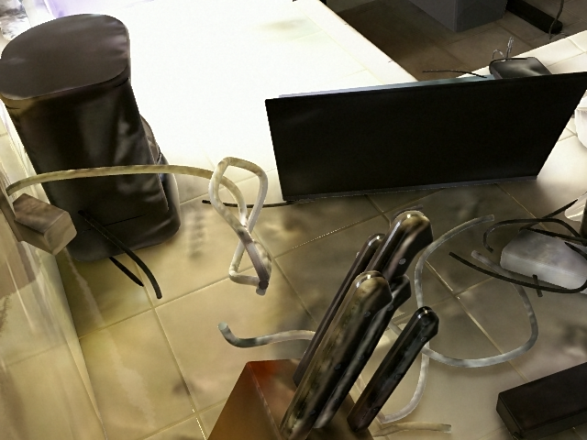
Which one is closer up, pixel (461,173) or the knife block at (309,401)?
the knife block at (309,401)
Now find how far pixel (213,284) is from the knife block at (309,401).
39.8 cm
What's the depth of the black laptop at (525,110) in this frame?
73.1 cm
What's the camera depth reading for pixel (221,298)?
79.7 cm
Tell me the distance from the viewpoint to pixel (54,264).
83.2 cm
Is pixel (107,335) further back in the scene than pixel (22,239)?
yes
